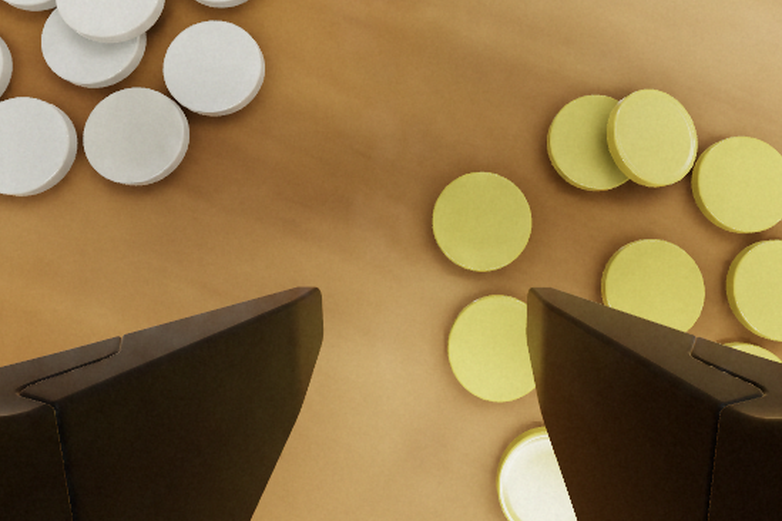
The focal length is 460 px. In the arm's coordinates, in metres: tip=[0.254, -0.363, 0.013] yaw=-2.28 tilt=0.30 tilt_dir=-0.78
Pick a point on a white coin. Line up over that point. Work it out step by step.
White coin: pixel (73, 64)
Spot straight below the gripper: (429, 297)
Gap right in the picture ≈ -0.103 m
Gap up in the picture ≈ 0.068 m
Picture right, in the arm's axes = (cos(yaw), sin(yaw)) = (cos(-2.28), sin(-2.28)) = (-0.651, -0.759)
Picture up, in the arm's axes = (-sin(yaw), cos(yaw)) = (0.759, -0.651)
Move = gap right · picture right + gap up · picture up = -0.103 · (-0.651, -0.759) + 0.068 · (0.759, -0.651) = (0.119, 0.034) m
New position = tip + move = (0.254, -0.363) + (0.119, 0.034) = (0.373, -0.329) m
Length of the move = √(0.119² + 0.034²) = 0.124 m
Lined up already (within 0.02 m)? 0.124 ≥ 0.02, so no
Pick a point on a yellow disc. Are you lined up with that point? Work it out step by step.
Yellow disc: pixel (771, 291)
Spot straight below the gripper: (429, 297)
Gap right in the picture ≈ 0.097 m
Gap up in the picture ≈ 0.003 m
Picture right, in the arm's axes = (cos(yaw), sin(yaw)) = (cos(-2.28), sin(-2.28)) = (-0.651, -0.759)
Picture up, in the arm's axes = (-sin(yaw), cos(yaw)) = (0.759, -0.651)
Move = gap right · picture right + gap up · picture up = 0.097 · (-0.651, -0.759) + 0.003 · (0.759, -0.651) = (-0.061, -0.076) m
New position = tip + move = (0.254, -0.363) + (-0.061, -0.076) = (0.193, -0.439) m
Length of the move = √((-0.061)² + (-0.076)²) = 0.097 m
Lined up (within 0.02 m)? 0.097 ≥ 0.02, so no
